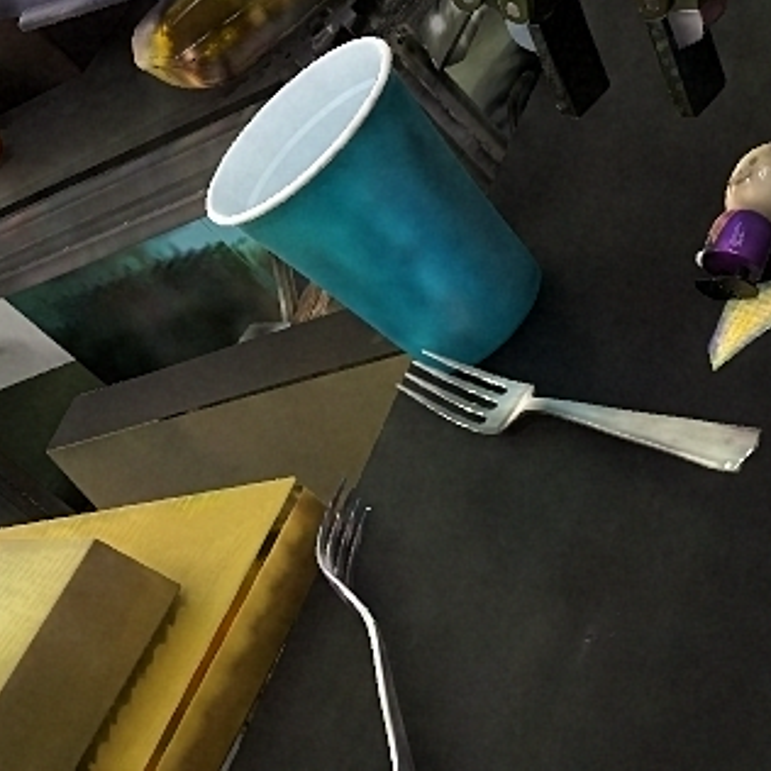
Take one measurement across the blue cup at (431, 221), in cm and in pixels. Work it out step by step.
True size ≈ 13.6 cm
Edge pixels: (263, 107), (536, 293)
Size in the image = √((536 - 263)² + (293 - 107)²) = 330 px
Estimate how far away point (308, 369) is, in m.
0.997
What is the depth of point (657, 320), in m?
0.655
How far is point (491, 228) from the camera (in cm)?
71.1
